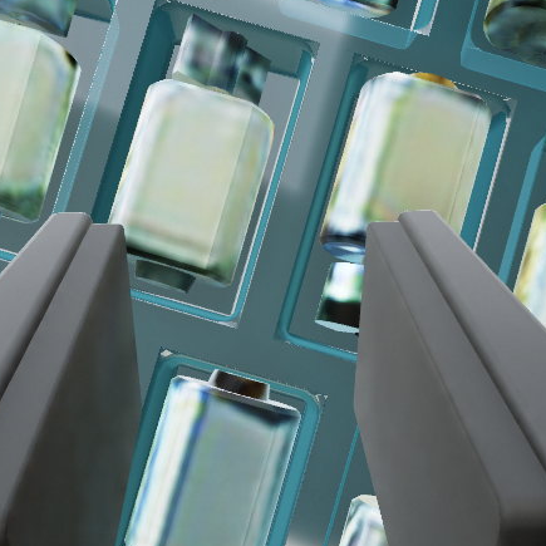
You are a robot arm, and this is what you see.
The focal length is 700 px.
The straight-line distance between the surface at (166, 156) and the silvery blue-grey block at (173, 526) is 5cm.
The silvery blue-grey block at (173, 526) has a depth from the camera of 9cm.
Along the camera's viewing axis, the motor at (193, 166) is 10cm out.
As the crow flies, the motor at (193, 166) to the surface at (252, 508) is 5cm.
